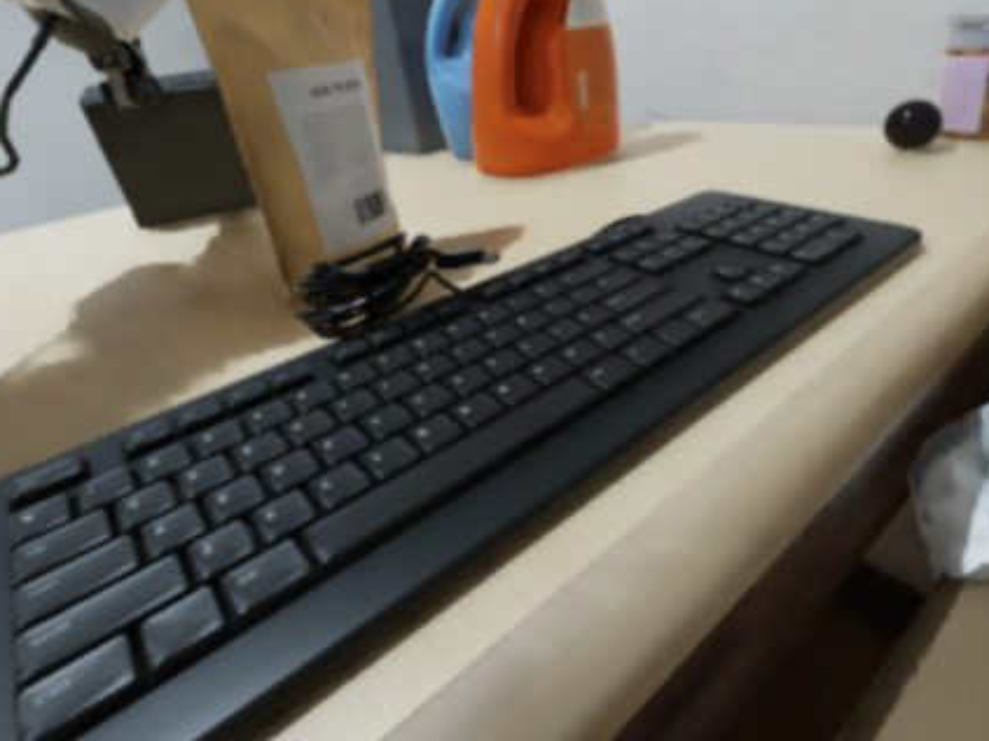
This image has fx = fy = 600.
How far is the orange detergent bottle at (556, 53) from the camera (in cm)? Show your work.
Physical size ≈ 15.7 cm
Opposite edges: (472, 57), (614, 51)
Apparent size = √((614 − 472)² + (57 − 51)²) = 142 px
Depth = focal length × physical size ÷ apparent size = 600 × 15.7 ÷ 142 = 66.3 cm
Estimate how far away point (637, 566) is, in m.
0.172
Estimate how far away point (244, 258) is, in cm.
51.0
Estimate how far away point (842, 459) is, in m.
0.217
